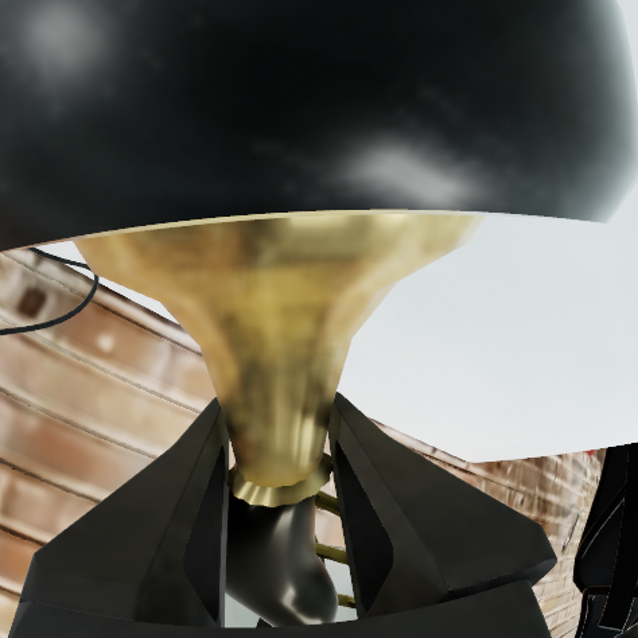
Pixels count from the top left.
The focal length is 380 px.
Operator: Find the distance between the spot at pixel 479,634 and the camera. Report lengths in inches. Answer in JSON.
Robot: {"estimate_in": 1.2}
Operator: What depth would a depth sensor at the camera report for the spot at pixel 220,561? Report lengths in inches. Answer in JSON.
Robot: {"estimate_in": 3.2}
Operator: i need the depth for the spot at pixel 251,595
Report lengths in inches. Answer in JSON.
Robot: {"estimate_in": 4.0}
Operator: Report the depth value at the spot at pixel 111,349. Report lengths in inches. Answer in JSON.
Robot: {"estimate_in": 13.1}
